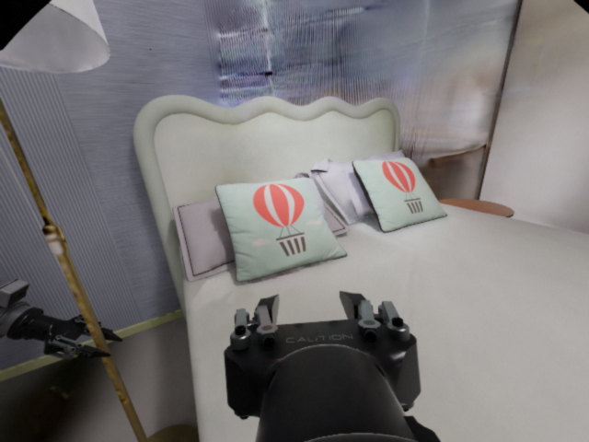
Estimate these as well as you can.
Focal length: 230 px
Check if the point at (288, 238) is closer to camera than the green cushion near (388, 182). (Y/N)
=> Y
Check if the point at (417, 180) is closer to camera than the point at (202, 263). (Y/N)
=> N
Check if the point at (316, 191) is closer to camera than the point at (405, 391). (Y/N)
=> N
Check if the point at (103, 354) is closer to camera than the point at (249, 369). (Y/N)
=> N
